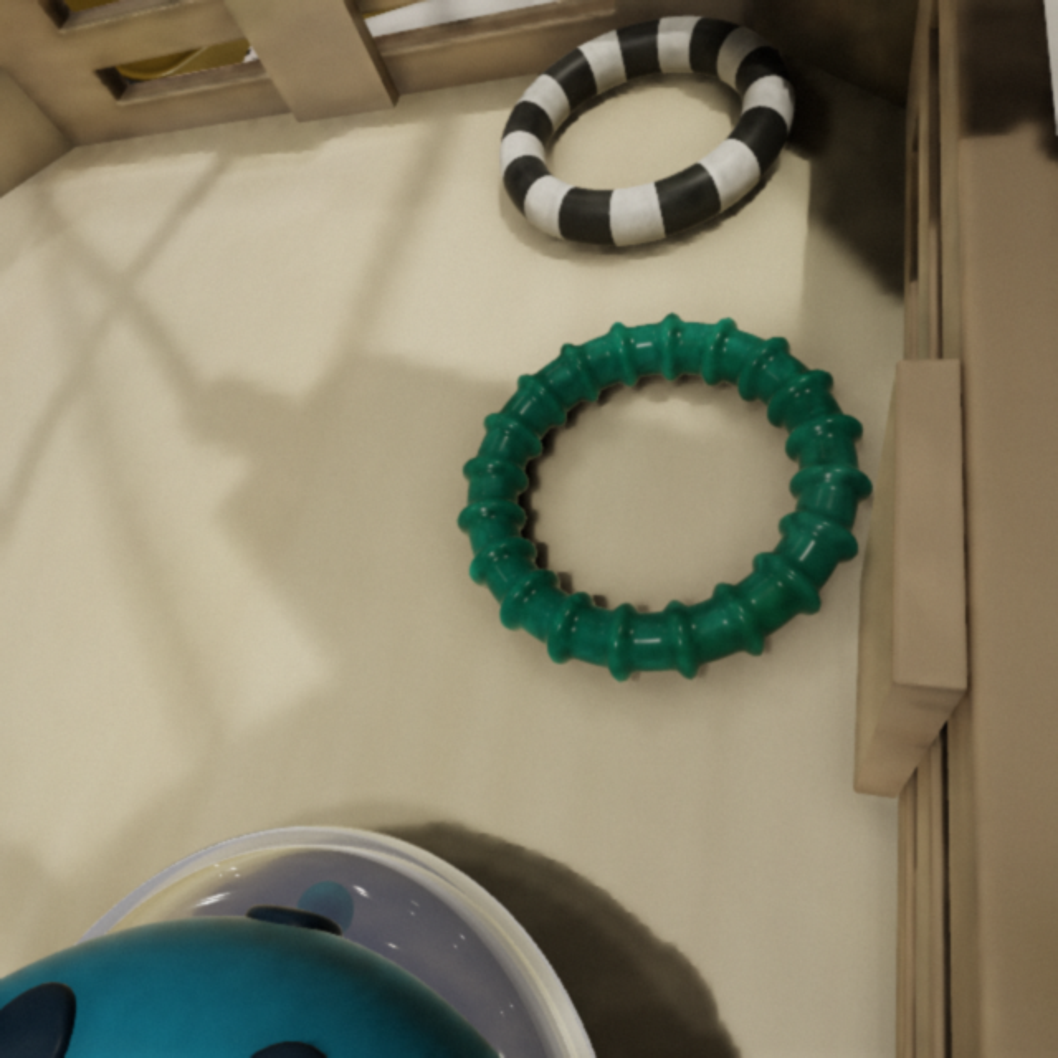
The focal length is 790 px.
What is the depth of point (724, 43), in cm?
16.2
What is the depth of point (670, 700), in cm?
11.5
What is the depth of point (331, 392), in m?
0.164
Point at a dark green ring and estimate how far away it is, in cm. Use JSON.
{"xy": [843, 486], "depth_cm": 11.1}
